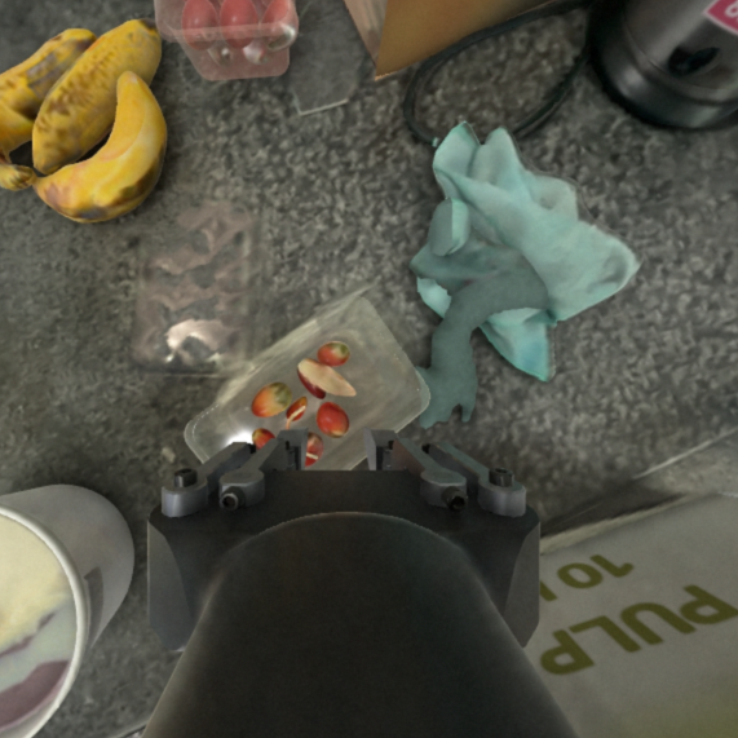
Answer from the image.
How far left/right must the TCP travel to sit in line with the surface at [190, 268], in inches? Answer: 4.5 inches to the left, approximately.
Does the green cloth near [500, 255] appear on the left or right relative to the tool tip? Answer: Going by the photo, right.
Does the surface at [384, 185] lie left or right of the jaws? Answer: Looks like right.
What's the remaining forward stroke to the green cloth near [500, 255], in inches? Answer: About 0.8 inches.
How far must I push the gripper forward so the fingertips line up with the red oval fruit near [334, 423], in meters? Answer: Still 0.018 meters.
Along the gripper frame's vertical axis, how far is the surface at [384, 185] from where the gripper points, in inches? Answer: You'd move 7.3 inches up.
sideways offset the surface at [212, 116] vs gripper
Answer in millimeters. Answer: Around 99 millimeters to the left.
